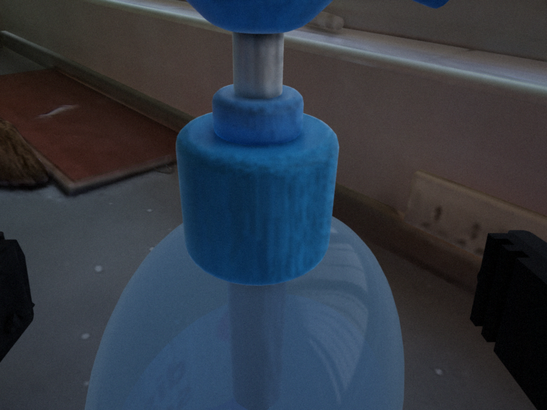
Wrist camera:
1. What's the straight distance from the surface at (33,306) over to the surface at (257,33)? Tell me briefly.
approx 5.9 centimetres
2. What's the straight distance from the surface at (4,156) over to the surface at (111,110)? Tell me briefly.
I get 21.8 centimetres.
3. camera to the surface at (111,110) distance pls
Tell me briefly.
76.8 centimetres, roughly.
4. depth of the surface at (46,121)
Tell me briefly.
The surface at (46,121) sits about 71.7 centimetres away.
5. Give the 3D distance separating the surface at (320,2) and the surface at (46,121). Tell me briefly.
Roughly 75.3 centimetres.
